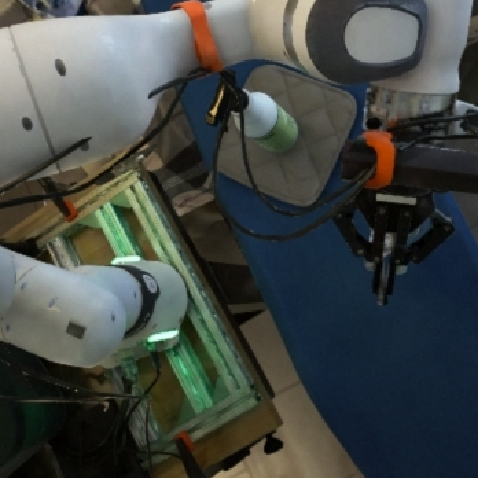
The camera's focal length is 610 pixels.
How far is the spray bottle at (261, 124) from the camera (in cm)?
92.2
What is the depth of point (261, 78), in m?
1.054
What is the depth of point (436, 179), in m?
0.528
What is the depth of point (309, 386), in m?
0.990
